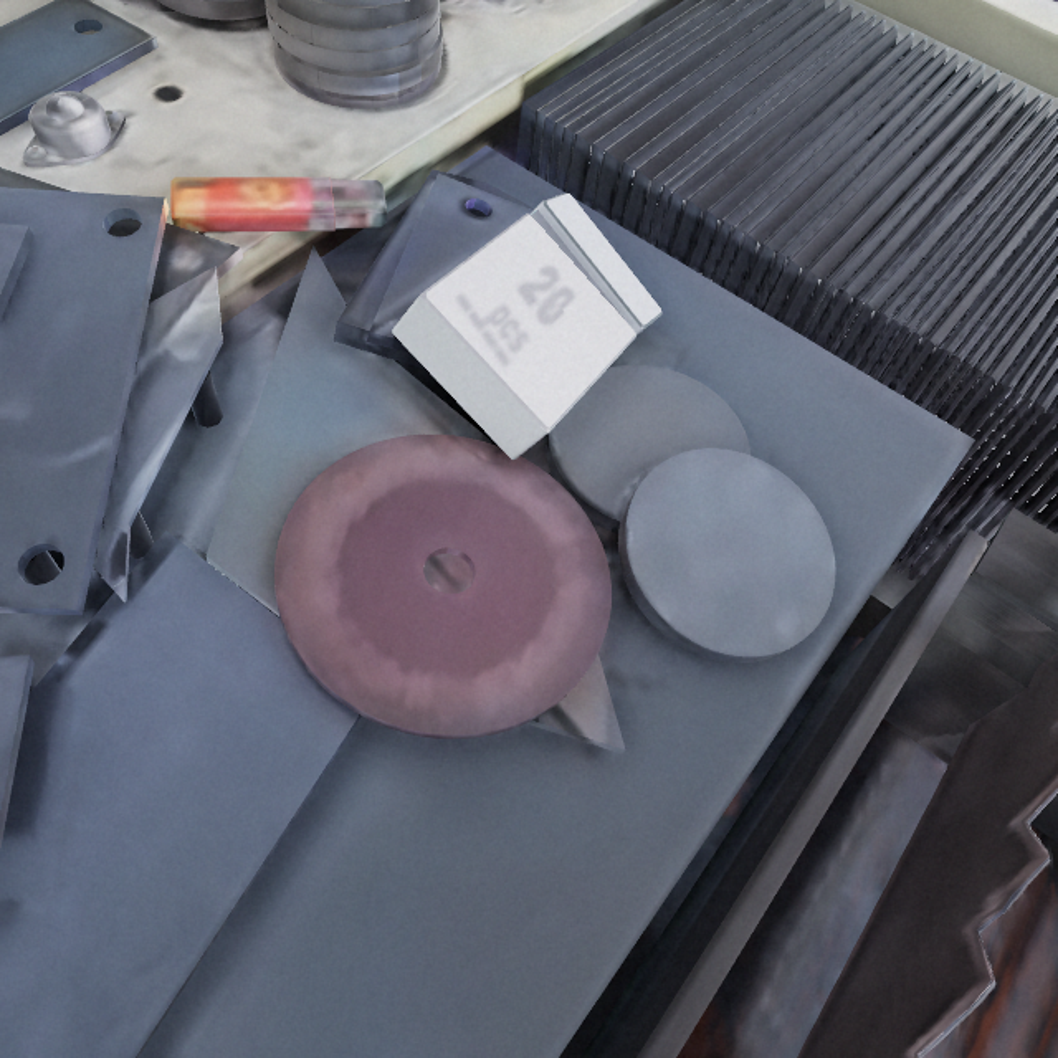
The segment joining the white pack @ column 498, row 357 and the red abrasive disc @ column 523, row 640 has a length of 3.6 inches.
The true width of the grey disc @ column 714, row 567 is 2.9 inches.
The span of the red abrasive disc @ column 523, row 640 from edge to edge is 4.2 inches.
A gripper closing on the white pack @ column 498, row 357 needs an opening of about 2.3 inches.
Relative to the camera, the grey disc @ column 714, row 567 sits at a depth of 11.8 inches.
